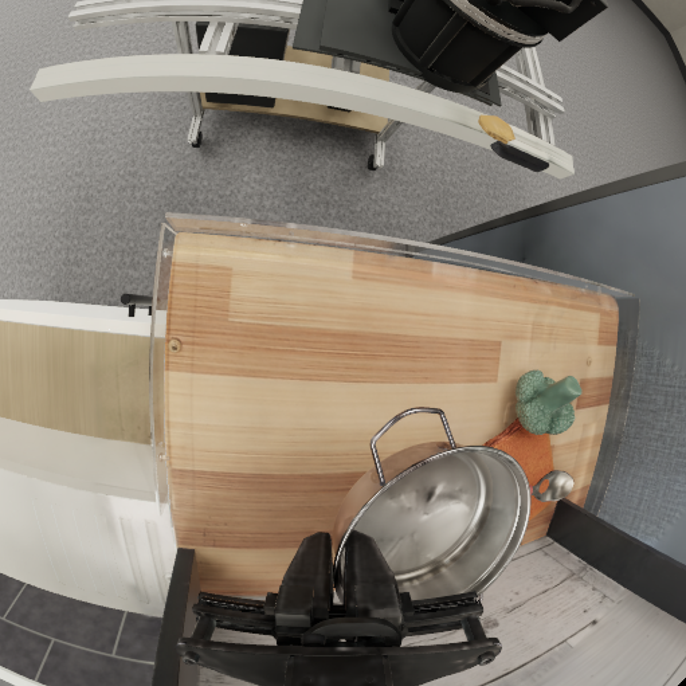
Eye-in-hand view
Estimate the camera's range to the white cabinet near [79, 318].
around 0.258 meters

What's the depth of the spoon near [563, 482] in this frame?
around 0.253 meters

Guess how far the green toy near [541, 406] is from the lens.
around 0.215 meters

